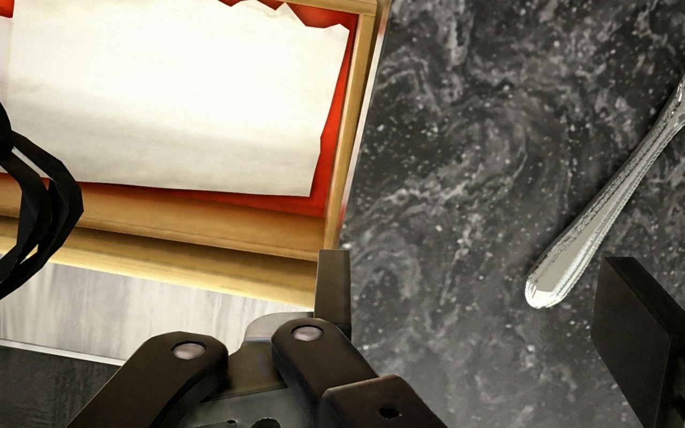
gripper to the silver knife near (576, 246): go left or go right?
Right!
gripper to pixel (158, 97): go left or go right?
Left!
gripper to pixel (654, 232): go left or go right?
Right!
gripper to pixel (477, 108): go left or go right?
Right!
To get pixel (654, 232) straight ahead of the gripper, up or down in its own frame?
Shift down.
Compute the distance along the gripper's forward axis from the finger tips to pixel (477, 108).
Still 16.2 cm.
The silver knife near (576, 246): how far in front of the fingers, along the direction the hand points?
Around 15.5 cm forward.
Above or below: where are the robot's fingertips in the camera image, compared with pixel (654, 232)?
In the camera image, the robot's fingertips are below pixel (654, 232).
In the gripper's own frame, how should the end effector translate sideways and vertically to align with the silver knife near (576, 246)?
Go 7.5 cm right and 5.3 cm down.
